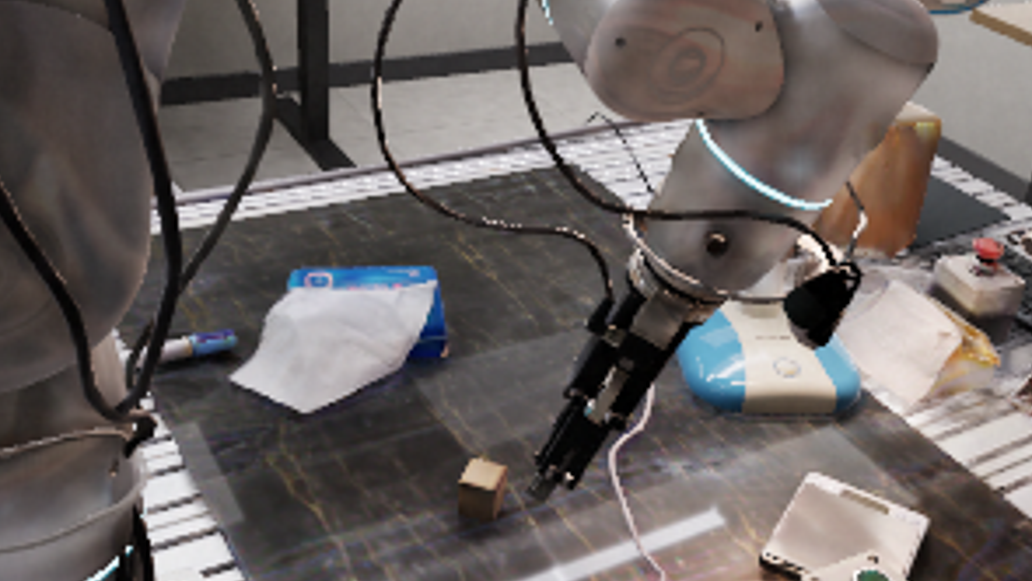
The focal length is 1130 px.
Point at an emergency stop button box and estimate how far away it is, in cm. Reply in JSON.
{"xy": [988, 281], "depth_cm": 116.2}
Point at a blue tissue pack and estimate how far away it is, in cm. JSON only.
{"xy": [334, 330], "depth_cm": 100.7}
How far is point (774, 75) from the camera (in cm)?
63.1
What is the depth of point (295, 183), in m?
1.317
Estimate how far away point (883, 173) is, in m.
1.229
